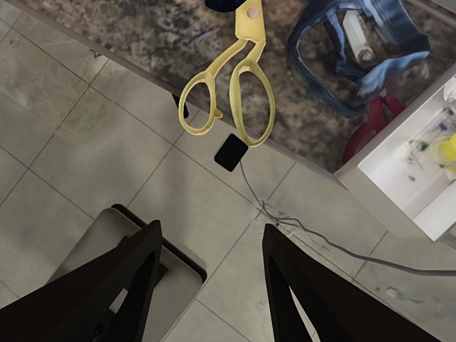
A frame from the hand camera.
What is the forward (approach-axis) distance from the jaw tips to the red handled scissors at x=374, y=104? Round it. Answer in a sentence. For the fingertips to be even with the red handled scissors at x=374, y=104, the arm must advance 0.13 m.
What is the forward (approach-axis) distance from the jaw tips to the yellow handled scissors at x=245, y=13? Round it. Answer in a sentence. For the fingertips to be even with the yellow handled scissors at x=245, y=13, the arm must advance 0.18 m.
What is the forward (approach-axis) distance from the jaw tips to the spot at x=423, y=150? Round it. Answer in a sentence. For the fingertips to be even with the spot at x=423, y=150, the arm must advance 0.11 m.
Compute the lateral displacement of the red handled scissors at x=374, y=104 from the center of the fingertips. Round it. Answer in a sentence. To be in line with the red handled scissors at x=374, y=104, the fingertips should slide 0.14 m right.
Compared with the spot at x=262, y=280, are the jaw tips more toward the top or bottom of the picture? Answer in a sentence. The jaw tips are nearer the top of the picture than the spot at x=262, y=280.
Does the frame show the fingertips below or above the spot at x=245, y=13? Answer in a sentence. In the frame, the fingertips are below the spot at x=245, y=13.
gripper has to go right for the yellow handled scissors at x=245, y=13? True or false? True
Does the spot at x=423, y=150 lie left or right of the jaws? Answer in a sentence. Relative to the end effector, the spot at x=423, y=150 falls on the right.
